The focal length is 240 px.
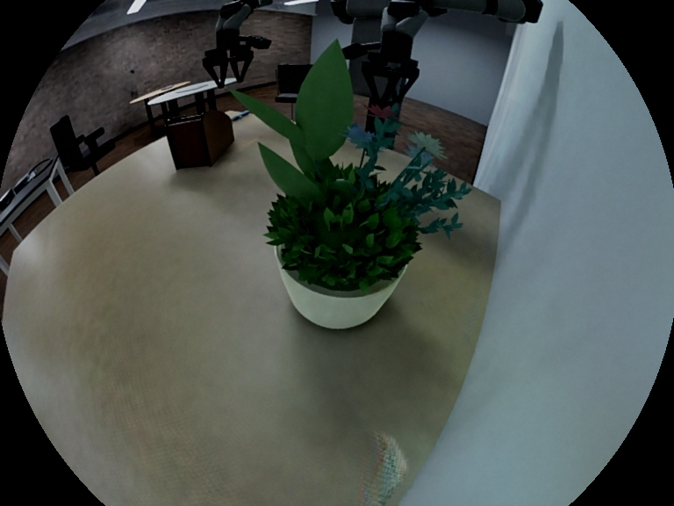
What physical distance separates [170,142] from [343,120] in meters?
0.475

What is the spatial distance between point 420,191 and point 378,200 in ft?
0.106

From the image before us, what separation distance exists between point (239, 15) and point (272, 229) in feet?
1.773

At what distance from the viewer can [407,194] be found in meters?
0.139

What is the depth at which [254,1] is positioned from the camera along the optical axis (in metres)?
0.305

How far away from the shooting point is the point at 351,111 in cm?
13.8

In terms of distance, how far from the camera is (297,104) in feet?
0.484

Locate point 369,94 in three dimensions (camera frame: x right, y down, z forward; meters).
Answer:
(0.106, -0.510, 0.638)

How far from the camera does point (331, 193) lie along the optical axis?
17.1 cm

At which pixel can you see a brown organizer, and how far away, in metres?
(193, 147), 0.415 metres

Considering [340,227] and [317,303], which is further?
[317,303]

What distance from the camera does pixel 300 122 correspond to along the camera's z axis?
15.8 centimetres

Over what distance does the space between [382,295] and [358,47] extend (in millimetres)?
437

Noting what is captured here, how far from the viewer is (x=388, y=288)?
181 mm

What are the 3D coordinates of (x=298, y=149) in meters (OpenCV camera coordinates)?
(-0.032, -0.087, 0.186)

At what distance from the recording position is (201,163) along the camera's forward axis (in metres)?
0.448

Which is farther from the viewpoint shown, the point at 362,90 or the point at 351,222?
the point at 362,90

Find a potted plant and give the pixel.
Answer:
[352, 219]

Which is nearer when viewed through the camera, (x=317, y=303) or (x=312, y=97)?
(x=312, y=97)
